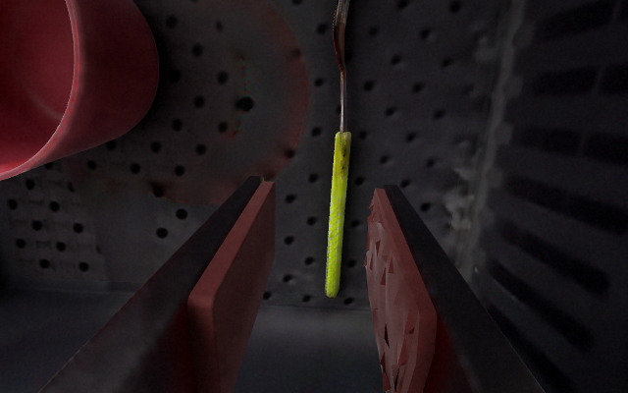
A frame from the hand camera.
Q1. What distance is the spot at (x=78, y=41) from the camera at? [centimeters]
A1. The spot at (x=78, y=41) sits about 10.1 centimetres away.

Q2. Distance of the spot at (x=78, y=41) relative to the green handled fork located at (x=333, y=286)? [centimeters]
A2. Somewhere around 15.7 centimetres.

Q3. Checking: how far is the spot at (x=30, y=186) from the spot at (x=622, y=72)? [centimeters]
A3. About 28.7 centimetres apart.

Q4. Please report the distance between the lens and the green handled fork located at (x=333, y=286). [centimeters]
A4. I'd estimate 18.6 centimetres.

Q5. Along the viewing direction, how far away is the spot at (x=195, y=67)? [centimeters]
A5. 17.2 centimetres.

Q6. From this vantage point, how far off is the spot at (x=30, y=186)? [centimeters]
A6. 19.2 centimetres, roughly.

